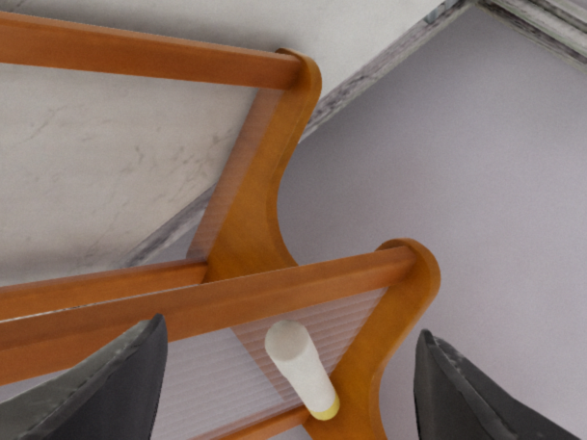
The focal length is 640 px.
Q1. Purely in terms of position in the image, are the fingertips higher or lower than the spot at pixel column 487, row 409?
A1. Higher.

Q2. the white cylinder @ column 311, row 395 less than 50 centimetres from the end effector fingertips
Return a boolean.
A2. True

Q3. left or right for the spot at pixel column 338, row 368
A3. Right.

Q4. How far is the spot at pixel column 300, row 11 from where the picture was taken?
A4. 40.2 centimetres.

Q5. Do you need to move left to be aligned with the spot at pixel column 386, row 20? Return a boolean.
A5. False

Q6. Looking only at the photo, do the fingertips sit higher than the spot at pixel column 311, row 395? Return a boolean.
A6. True.

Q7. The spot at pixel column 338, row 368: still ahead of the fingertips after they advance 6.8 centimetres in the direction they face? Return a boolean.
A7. True

